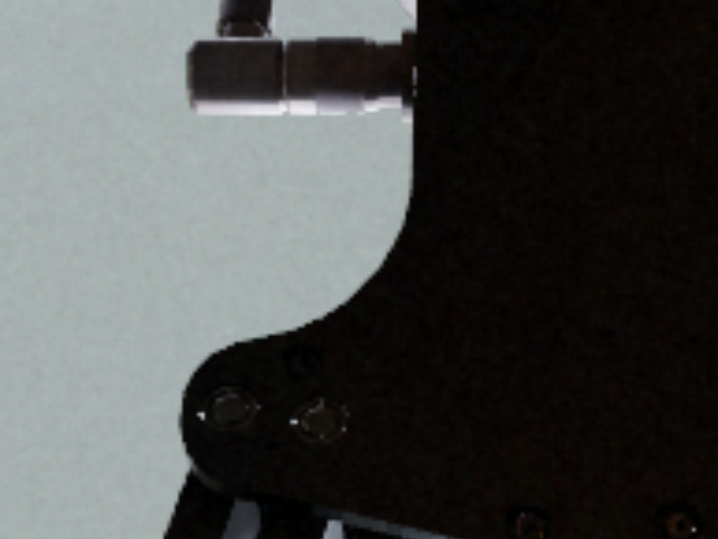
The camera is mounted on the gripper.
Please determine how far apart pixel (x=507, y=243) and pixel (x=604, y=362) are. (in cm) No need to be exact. 2
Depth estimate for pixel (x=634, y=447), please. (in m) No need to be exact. 0.23
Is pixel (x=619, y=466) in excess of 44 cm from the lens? No
